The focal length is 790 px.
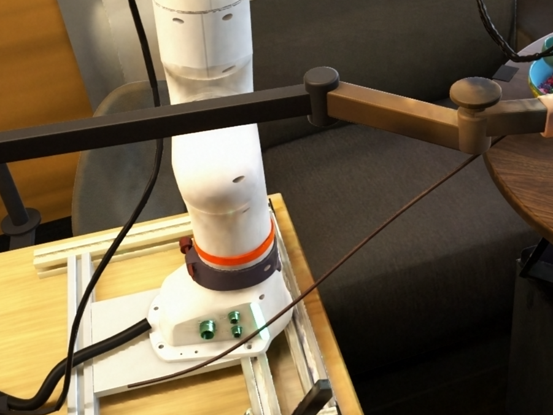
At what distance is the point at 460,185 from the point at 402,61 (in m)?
0.445

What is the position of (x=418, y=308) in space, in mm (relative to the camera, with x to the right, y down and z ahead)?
(362, 258, 2026)

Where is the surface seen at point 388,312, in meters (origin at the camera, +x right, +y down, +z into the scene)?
(0.283, 0.264, 2.003)

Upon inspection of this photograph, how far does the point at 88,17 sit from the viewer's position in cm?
249.2

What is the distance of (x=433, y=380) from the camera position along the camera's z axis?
2.142 meters

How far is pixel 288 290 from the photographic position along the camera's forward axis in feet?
4.169

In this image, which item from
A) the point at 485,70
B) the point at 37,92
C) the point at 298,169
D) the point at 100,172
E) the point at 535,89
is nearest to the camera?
the point at 535,89

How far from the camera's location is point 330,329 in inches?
48.59

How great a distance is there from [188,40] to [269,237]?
0.332 meters

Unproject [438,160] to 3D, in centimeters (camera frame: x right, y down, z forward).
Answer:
(44.9, -13.0, 218.8)

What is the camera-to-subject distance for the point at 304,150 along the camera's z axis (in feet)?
7.594

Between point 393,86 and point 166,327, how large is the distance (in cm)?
139.8

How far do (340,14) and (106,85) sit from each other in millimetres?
876

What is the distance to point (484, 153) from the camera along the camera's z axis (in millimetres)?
1183

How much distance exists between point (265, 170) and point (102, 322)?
1091 millimetres

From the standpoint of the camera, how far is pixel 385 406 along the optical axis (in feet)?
6.892

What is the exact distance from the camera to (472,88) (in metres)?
0.681

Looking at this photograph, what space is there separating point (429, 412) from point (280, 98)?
4.951ft

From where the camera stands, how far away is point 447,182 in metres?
2.111

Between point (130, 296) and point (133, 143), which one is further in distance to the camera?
point (133, 143)

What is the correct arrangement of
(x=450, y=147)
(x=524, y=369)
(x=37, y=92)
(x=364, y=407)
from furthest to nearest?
(x=37, y=92) → (x=364, y=407) → (x=524, y=369) → (x=450, y=147)

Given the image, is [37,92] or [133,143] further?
[37,92]

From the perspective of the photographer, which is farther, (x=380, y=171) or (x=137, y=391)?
(x=380, y=171)
